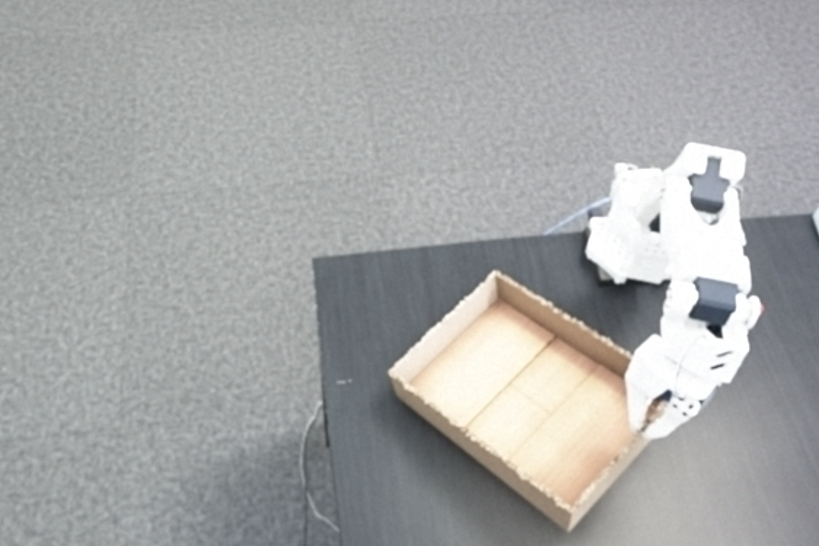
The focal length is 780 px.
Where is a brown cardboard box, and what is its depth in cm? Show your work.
Pixel: (553, 373)
Endpoints: (443, 318), (627, 465)
Size in pixels = √((627 - 443)² + (465 - 318)²) = 236 px
Actual size ≈ 23.6 cm
Depth = focal length × actual size / size in pixels = 780 × 23.6 / 236 = 78.0 cm
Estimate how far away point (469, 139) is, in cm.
166.8
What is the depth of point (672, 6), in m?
1.961
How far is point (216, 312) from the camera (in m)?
1.397
